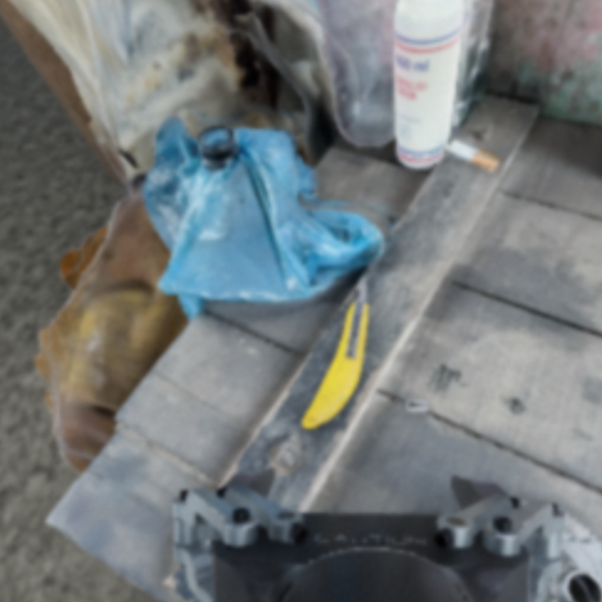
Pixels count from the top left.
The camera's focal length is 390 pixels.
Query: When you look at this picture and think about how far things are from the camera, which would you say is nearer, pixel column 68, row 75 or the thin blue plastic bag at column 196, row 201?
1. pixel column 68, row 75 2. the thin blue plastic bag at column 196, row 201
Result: 2.
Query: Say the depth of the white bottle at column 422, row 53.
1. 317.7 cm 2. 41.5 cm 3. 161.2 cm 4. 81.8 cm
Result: 2.
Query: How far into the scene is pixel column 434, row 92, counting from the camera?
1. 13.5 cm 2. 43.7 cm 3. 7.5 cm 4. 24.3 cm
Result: 2.
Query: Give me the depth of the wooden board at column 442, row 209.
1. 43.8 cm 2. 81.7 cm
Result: 1.
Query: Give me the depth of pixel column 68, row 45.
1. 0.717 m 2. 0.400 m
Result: 1.
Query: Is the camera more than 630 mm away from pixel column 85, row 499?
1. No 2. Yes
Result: 1.
